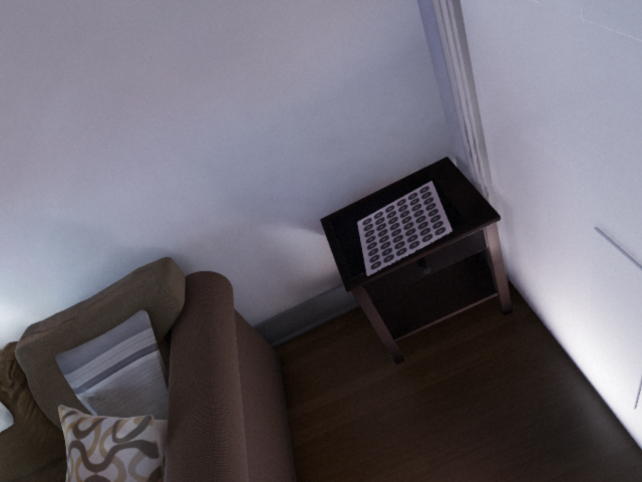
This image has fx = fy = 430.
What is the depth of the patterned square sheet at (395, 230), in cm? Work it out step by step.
Physical span ≈ 31.8 cm
Edge pixels: (362, 248), (442, 206)
Span in the image = √((442 - 362)² + (248 - 206)²) = 90 px
Depth = focal length × physical span / span in the image = 430 × 31.8 / 90 = 151.9 cm
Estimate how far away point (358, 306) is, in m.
2.168
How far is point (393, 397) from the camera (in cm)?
179.5
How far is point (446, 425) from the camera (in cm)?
164.2
